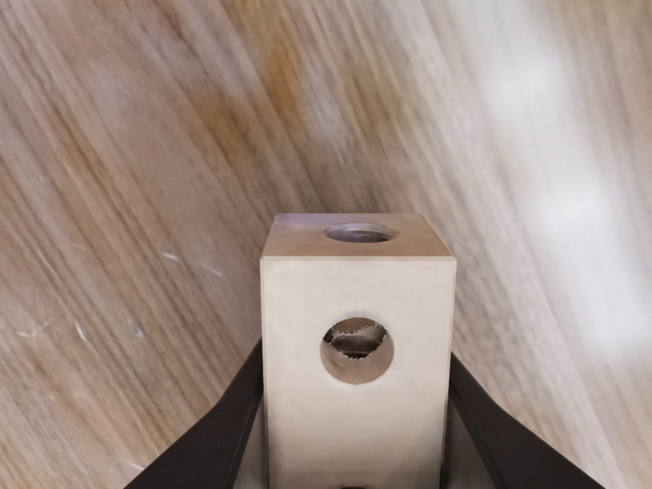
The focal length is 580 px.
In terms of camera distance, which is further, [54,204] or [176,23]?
[54,204]

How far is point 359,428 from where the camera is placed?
9.4cm

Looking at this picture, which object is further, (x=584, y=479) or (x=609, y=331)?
(x=609, y=331)

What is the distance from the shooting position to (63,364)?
239 mm

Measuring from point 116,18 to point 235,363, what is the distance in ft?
0.425

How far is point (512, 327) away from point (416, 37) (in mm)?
101

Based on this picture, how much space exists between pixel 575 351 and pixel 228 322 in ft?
0.405

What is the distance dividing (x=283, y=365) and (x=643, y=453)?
0.171 metres

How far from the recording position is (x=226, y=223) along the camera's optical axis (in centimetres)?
20.8

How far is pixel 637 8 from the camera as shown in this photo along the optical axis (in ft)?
0.546

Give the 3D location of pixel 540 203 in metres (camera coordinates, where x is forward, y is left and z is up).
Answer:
(0.186, -0.069, 0.013)

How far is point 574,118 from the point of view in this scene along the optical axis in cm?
17.7

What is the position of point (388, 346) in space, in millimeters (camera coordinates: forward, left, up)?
(96, -10, -17)

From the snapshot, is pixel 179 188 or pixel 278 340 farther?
pixel 179 188

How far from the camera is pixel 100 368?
0.775 feet

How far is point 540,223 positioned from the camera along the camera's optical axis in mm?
188

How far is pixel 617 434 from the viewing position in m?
0.203

